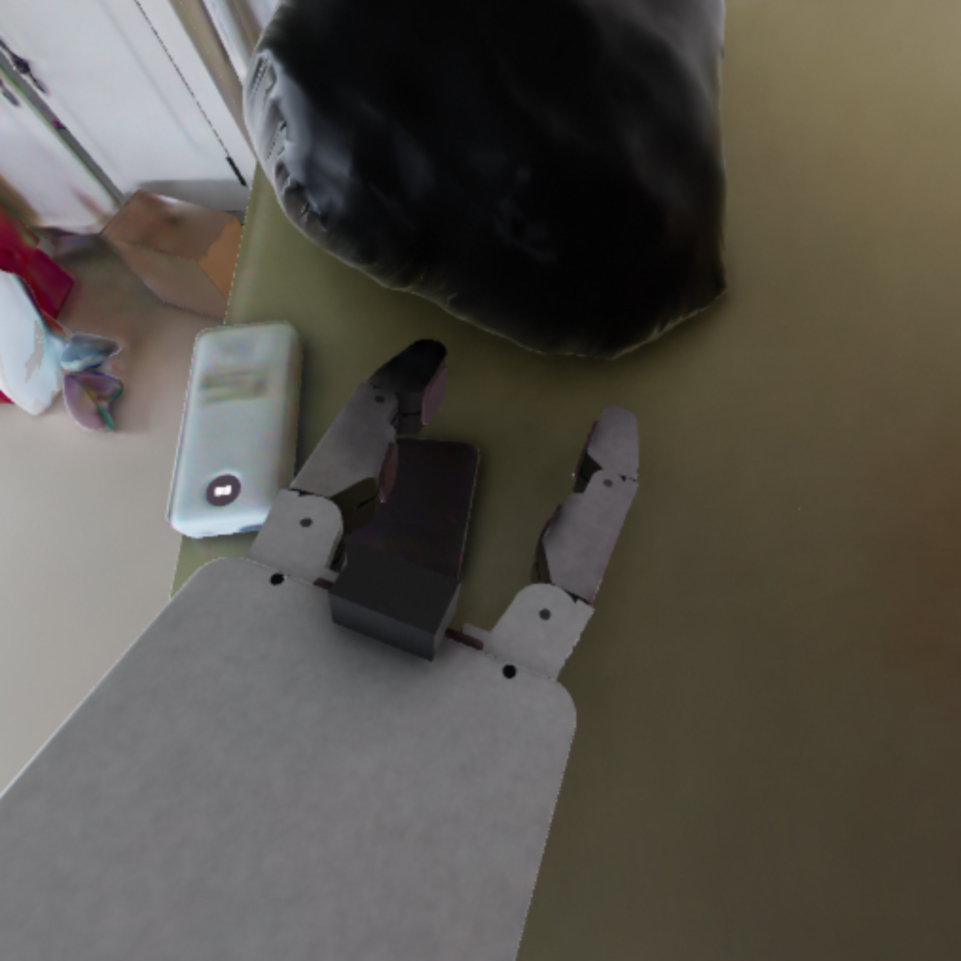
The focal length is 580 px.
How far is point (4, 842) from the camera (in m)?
0.159
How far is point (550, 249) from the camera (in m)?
0.308
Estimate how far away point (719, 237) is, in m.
0.402
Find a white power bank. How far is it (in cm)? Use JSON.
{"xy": [245, 397], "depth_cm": 38.4}
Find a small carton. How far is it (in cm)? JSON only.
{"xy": [169, 234], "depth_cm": 120.6}
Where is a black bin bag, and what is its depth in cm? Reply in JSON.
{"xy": [406, 74], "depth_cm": 28.1}
